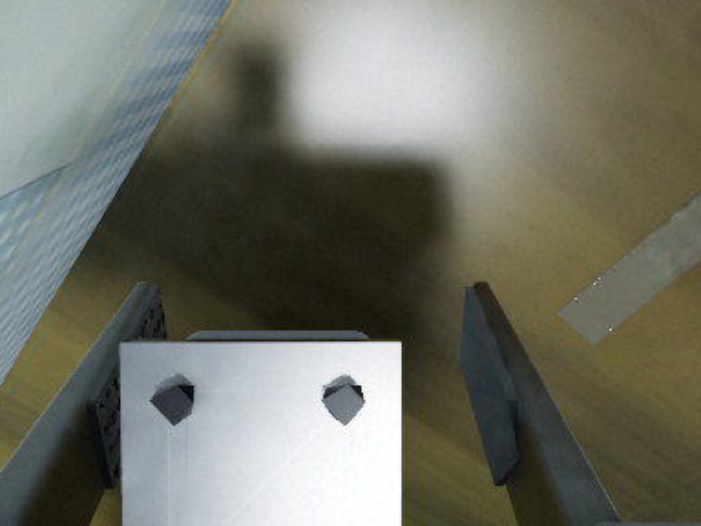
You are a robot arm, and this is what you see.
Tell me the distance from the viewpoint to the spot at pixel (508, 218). Roughly 28.6 cm
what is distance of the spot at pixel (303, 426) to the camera Roughly 5.9 cm
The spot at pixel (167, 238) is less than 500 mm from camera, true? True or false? True
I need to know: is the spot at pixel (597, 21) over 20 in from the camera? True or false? False
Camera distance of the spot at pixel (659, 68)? Roughly 26.3 cm
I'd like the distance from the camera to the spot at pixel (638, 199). Roughly 28.4 cm
